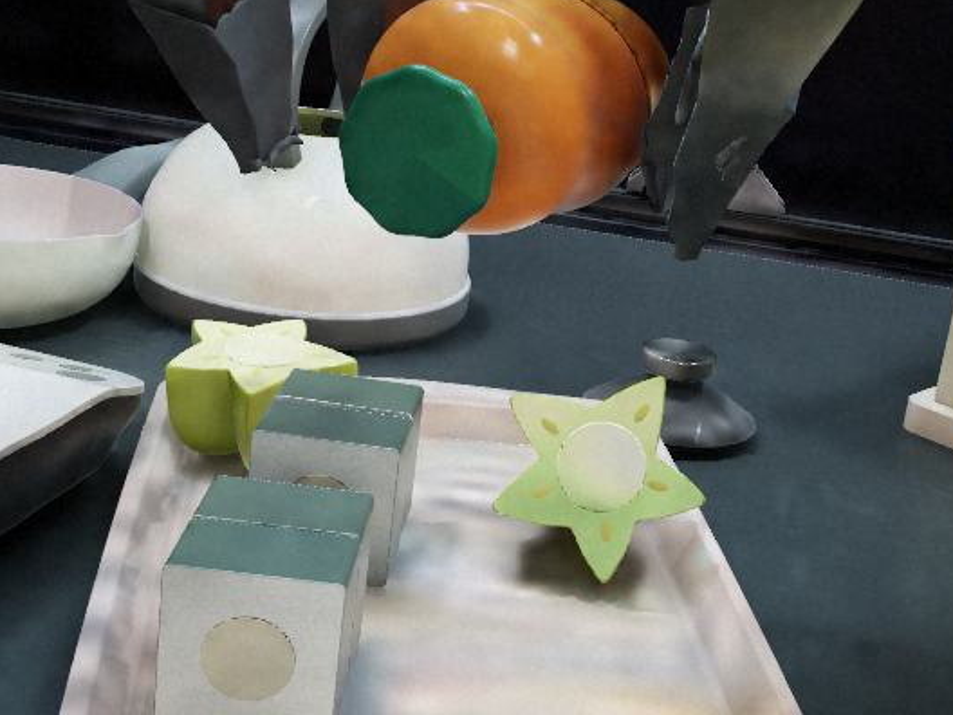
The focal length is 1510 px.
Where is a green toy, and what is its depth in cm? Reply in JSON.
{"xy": [596, 470], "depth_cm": 37.4}
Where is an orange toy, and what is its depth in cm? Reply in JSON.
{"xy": [529, 65], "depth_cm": 20.7}
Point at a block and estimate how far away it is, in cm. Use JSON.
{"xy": [277, 501], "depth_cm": 32.1}
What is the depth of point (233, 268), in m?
0.513
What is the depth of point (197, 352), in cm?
41.5
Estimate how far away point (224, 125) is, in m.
0.207
